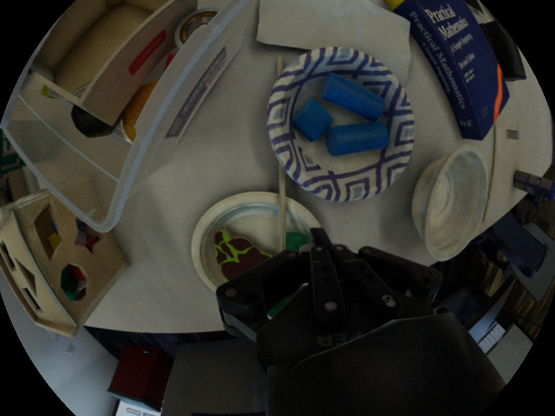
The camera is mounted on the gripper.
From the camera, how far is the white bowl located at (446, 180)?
about 22.0 centimetres

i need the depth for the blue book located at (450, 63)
about 13.7 centimetres

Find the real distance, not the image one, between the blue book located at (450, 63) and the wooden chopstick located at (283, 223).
about 29.9 centimetres

